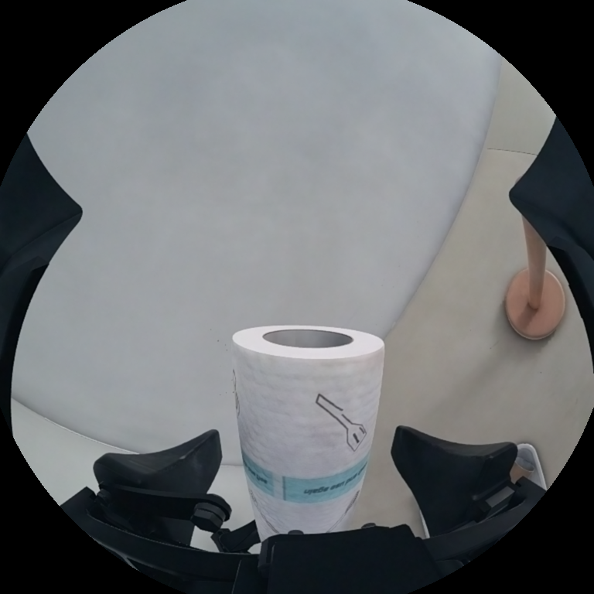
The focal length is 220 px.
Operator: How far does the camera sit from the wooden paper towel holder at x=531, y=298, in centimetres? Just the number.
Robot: 19.5
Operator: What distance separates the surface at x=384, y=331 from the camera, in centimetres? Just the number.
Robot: 51.7
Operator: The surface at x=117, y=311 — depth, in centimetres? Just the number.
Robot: 29.7
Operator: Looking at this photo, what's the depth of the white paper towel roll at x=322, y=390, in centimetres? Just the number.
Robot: 7.4
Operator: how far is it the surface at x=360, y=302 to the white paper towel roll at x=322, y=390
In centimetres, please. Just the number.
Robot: 39.2
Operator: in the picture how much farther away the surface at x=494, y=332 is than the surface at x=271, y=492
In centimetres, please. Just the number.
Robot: 21.1
